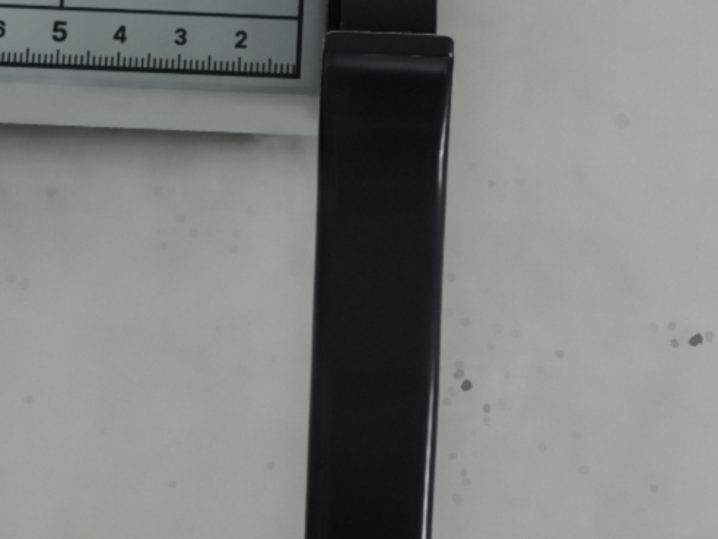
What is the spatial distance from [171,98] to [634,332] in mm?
96

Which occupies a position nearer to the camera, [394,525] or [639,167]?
[394,525]

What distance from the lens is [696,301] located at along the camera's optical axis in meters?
0.267

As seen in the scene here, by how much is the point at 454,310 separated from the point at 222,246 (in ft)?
0.148

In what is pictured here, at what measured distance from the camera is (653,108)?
0.273 metres

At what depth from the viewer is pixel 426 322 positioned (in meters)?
0.200

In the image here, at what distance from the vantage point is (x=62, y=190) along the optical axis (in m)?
0.269

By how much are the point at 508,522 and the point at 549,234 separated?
0.054 metres

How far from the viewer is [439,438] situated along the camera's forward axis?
26.2 centimetres

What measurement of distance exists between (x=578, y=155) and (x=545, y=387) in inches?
1.76

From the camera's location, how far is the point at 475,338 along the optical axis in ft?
0.871

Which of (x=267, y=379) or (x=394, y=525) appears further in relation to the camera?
(x=267, y=379)

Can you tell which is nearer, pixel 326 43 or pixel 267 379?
pixel 326 43

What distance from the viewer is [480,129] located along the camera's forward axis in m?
0.272

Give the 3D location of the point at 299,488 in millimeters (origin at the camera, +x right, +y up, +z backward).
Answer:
(-11, -40, -261)

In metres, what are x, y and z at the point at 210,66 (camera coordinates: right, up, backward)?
(-0.025, 0.034, -0.236)

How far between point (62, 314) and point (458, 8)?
95mm

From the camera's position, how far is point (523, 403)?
264mm

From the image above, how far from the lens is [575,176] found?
10.65 inches

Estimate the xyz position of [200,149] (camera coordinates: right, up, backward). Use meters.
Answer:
(-0.030, 0.023, -0.270)

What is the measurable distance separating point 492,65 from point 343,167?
77 millimetres
